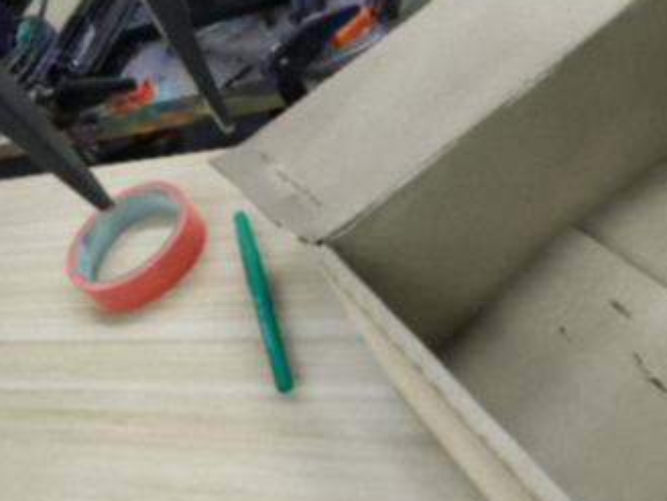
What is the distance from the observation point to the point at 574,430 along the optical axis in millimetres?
282

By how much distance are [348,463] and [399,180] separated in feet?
0.453

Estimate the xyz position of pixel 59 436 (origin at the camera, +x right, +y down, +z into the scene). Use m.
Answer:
(-0.156, 0.106, 0.399)

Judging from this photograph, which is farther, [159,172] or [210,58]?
[210,58]

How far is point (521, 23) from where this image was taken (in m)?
0.309

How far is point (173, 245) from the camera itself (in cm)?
42.9

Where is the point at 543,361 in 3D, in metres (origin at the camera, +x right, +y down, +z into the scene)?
(0.093, 0.049, 0.303)

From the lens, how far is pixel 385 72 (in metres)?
0.348

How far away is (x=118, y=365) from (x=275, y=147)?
0.170m

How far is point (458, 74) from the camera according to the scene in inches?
12.04

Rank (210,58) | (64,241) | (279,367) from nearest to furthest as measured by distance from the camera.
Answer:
(279,367), (64,241), (210,58)

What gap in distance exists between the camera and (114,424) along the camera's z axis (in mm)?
389

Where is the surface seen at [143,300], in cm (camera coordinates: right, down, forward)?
(-11.9, 3.1, 43.7)

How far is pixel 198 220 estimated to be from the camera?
0.456 m

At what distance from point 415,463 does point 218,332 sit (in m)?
0.148

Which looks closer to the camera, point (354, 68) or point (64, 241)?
point (354, 68)

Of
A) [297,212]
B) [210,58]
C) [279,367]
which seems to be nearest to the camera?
[297,212]

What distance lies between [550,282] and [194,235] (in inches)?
9.02

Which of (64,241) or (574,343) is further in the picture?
(64,241)

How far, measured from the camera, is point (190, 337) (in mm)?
409

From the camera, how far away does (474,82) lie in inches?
11.56

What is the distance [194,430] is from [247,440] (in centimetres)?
3.4

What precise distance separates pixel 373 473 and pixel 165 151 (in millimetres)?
446
